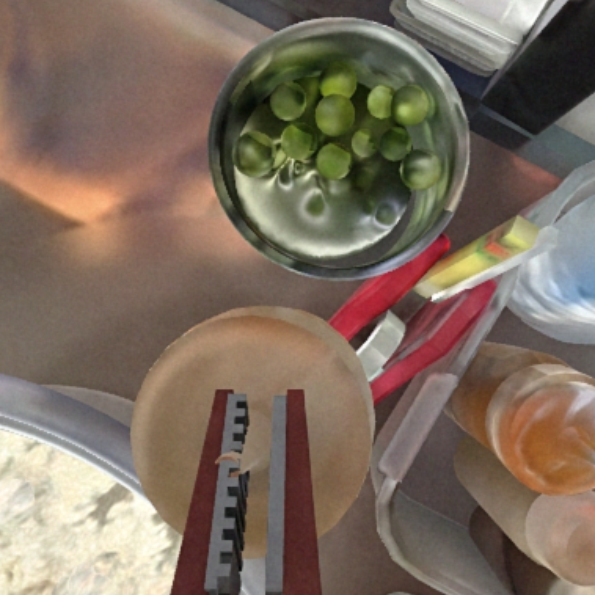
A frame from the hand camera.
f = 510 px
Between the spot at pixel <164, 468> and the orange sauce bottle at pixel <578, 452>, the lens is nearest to the spot at pixel <164, 468>.
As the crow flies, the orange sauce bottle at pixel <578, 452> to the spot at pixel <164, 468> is twenty centimetres.
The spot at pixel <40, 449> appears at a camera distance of thirty-eight centimetres.
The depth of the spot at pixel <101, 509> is thirty-nine centimetres.
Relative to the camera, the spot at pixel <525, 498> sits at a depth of twenty-nine centimetres.
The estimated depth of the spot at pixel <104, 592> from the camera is thirty-four centimetres.
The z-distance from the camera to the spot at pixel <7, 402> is twenty-four centimetres.
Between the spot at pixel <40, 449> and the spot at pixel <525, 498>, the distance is thirty-three centimetres.
